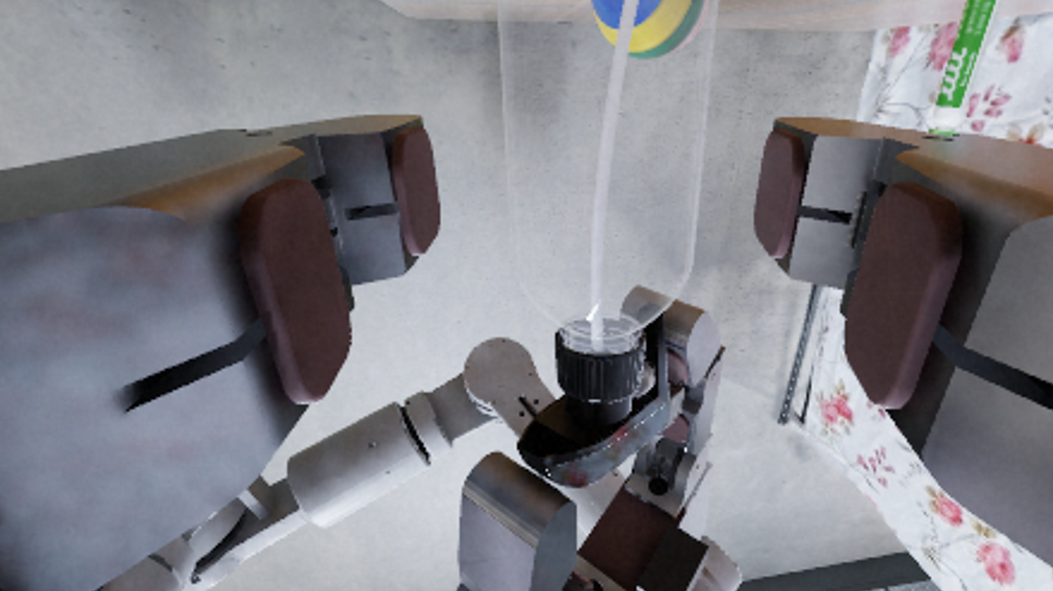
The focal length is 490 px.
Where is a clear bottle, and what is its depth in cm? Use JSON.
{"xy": [594, 15], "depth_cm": 11.1}
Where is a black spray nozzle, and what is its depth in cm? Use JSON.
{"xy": [597, 424], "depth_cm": 17.3}
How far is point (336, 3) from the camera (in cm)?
71.9
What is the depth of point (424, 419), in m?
0.57
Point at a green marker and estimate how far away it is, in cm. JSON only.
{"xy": [982, 17], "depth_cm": 27.6}
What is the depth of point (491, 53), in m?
0.79
